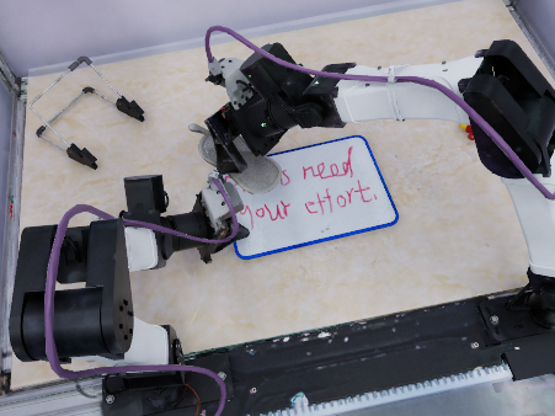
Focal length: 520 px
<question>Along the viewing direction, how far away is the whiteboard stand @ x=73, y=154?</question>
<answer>1037 mm.</answer>
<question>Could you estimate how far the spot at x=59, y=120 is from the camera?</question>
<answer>1115 mm.</answer>
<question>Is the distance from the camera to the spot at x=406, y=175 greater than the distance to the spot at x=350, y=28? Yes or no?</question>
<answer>No.</answer>
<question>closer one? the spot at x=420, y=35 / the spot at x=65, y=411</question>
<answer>The spot at x=65, y=411.</answer>
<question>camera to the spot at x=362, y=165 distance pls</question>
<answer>1015 mm.</answer>
